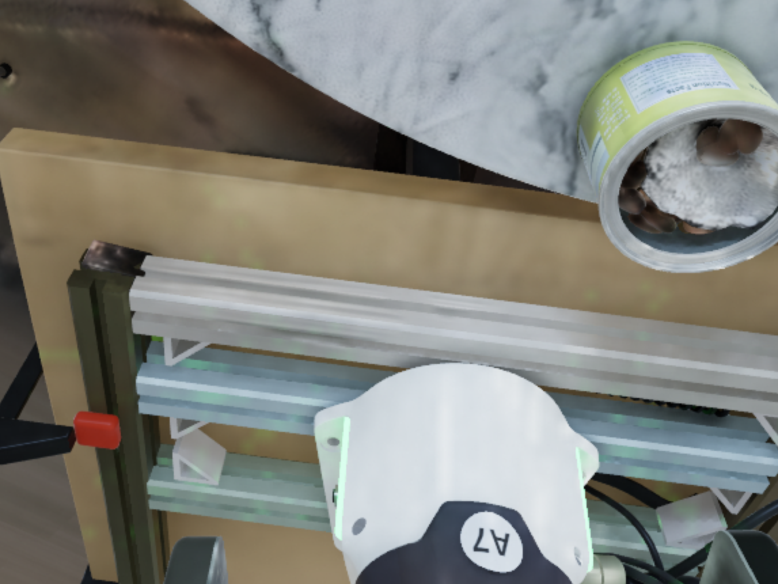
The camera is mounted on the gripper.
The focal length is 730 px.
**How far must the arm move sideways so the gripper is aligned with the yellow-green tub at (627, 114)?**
100 mm to the right

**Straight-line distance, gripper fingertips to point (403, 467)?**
around 306 mm

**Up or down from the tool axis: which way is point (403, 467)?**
down

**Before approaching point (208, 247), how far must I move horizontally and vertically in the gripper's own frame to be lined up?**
107 mm to the left / 138 mm down

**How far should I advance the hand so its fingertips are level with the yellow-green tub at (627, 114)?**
around 208 mm

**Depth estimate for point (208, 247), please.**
around 462 mm

